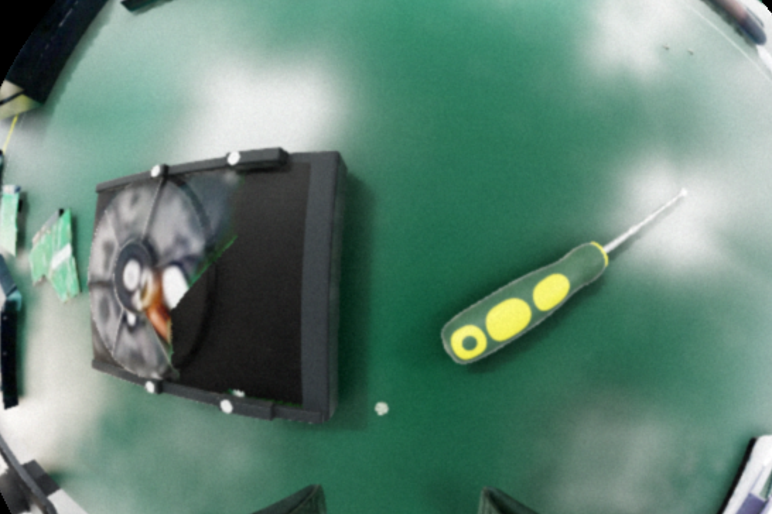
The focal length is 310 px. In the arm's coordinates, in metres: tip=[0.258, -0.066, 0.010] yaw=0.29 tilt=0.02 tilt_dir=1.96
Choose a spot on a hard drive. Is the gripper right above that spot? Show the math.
Hard drive: at (263, 338)
Spot straight below the gripper: (402, 422)
Offset right in the picture ~ -0.052 m
Offset up in the picture ~ 0.040 m
Picture right, in the arm's axes = (cos(yaw), sin(yaw)) = (cos(0.29), sin(0.29)) = (0.958, 0.286)
Picture up, in the arm's axes = (-sin(yaw), cos(yaw)) = (-0.286, 0.958)
Move = offset right * picture right + offset up * picture up = -0.052 * (0.958, 0.286) + 0.040 * (-0.286, 0.958) = (-0.061, 0.023) m
New position = tip + move = (0.258, -0.066) + (-0.061, 0.023) = (0.197, -0.043) m
Distance to move = sqrt((-0.061)**2 + 0.023**2) = 0.065 m
Lined up (within 0.02 m)? 0.065 >= 0.02, so no
